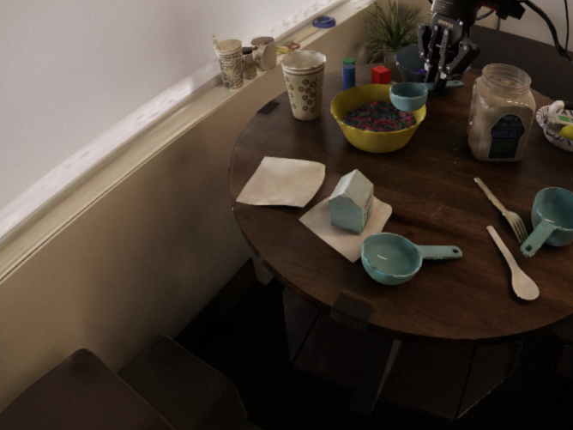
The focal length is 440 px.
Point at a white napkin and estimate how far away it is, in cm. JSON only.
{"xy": [295, 181], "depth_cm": 73.9}
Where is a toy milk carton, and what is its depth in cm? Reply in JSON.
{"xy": [346, 203], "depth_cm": 60.2}
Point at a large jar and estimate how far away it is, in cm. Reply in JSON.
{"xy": [488, 131], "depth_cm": 67.8}
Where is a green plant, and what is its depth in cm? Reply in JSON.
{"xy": [393, 44], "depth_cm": 194.6}
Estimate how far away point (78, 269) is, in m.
1.088
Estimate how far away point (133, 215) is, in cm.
119.7
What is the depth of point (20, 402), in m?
0.803
